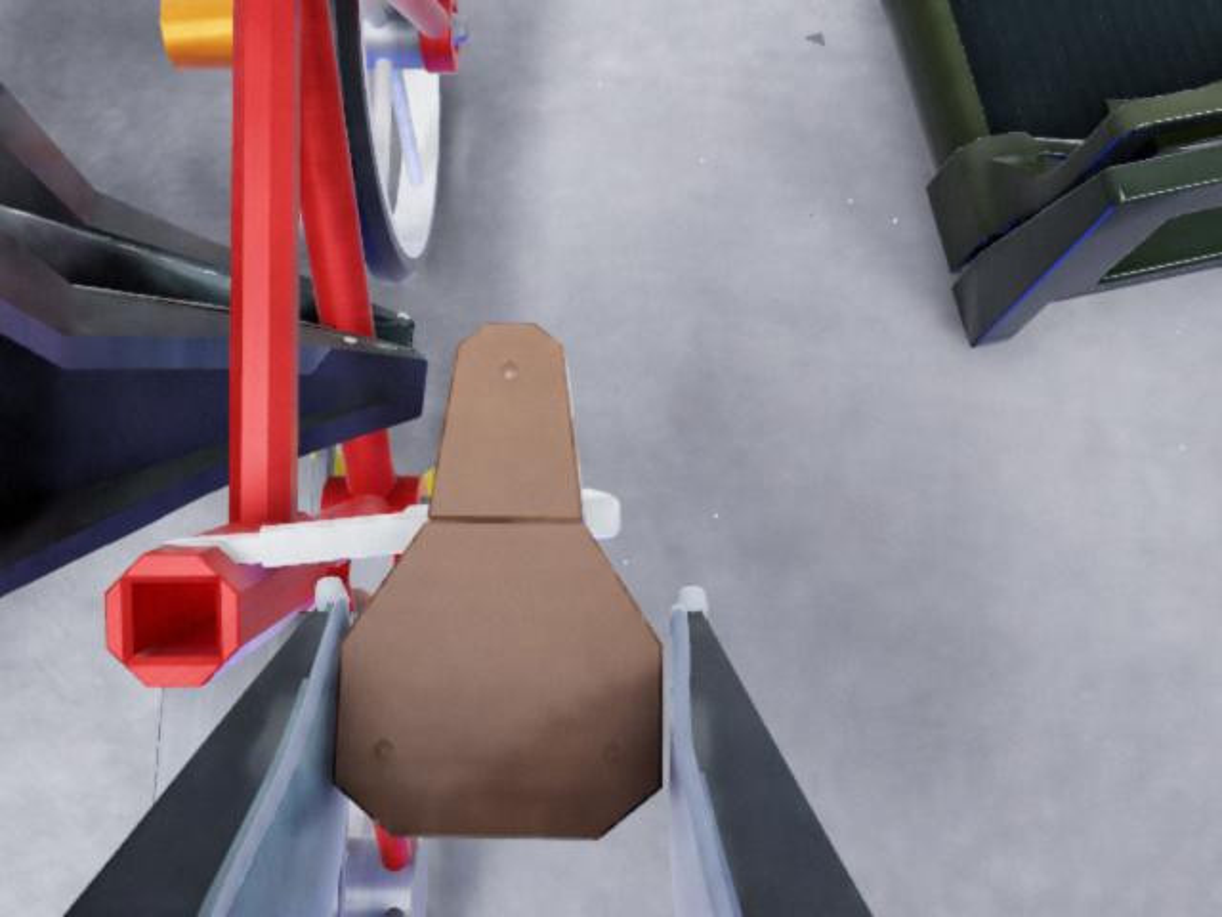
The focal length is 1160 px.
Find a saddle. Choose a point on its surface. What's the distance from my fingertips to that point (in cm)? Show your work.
Where the fingertips would meet: at (511, 642), depth ~ 10.2 cm
Saddle: at (489, 633), depth ~ 9.3 cm
Forward = object depth - fingertip depth = 9.3 - 10.2 = -0.9 cm
Right of the fingertips ~ -0.1 cm
Down from the fingertips ~ -0.2 cm
Distance = sqrt(forward**2 + right**2 + down**2) = sqrt((-0.9)**2 + (-0.1)**2 + (-0.2)**2) = 0.9 cm
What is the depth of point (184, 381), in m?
0.185
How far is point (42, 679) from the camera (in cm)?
25.4
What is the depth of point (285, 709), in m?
0.087
